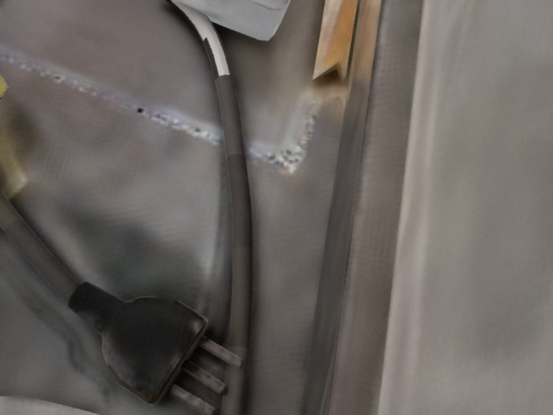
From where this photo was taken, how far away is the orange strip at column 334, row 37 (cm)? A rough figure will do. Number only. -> 25
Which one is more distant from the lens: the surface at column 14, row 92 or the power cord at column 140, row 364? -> surface at column 14, row 92
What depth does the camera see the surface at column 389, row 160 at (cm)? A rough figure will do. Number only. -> 18
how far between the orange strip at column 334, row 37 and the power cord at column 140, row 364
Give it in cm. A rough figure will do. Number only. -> 16
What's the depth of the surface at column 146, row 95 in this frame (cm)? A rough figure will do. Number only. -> 25
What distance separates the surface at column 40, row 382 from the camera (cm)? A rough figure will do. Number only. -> 21
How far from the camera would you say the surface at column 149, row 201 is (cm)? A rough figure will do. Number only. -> 23
